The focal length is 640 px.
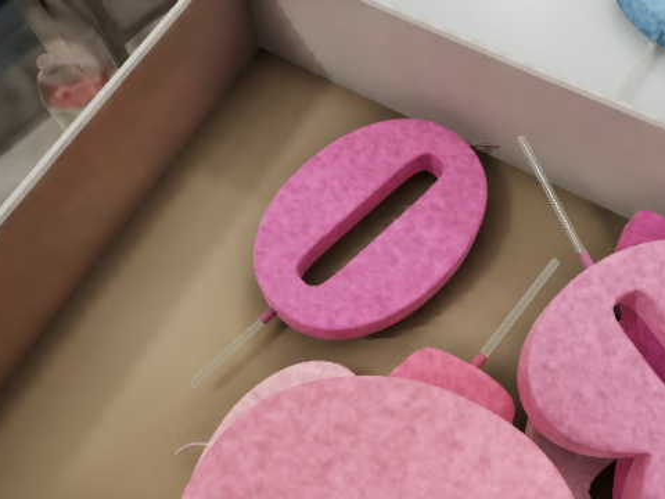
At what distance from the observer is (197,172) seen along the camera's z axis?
7.87 inches

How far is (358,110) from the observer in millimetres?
206

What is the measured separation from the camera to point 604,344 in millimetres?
140

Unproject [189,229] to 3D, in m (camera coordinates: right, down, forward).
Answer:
(-0.042, -0.006, 0.193)

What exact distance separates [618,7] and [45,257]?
0.20m

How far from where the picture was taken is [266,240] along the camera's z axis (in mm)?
178

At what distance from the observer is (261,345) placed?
178 millimetres

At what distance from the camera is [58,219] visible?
16.6 centimetres

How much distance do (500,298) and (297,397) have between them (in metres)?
0.09

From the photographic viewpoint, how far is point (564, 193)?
193 mm

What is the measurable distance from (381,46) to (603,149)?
0.221 feet

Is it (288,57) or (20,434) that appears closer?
(20,434)

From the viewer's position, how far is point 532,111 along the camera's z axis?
171mm

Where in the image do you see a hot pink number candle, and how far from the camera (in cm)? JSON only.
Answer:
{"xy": [342, 179], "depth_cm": 18.4}

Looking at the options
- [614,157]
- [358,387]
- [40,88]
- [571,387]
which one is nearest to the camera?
[358,387]

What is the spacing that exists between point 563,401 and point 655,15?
143mm

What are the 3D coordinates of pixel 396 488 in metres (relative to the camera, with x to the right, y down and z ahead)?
(0.010, 0.039, 0.103)

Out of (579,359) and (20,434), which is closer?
(579,359)
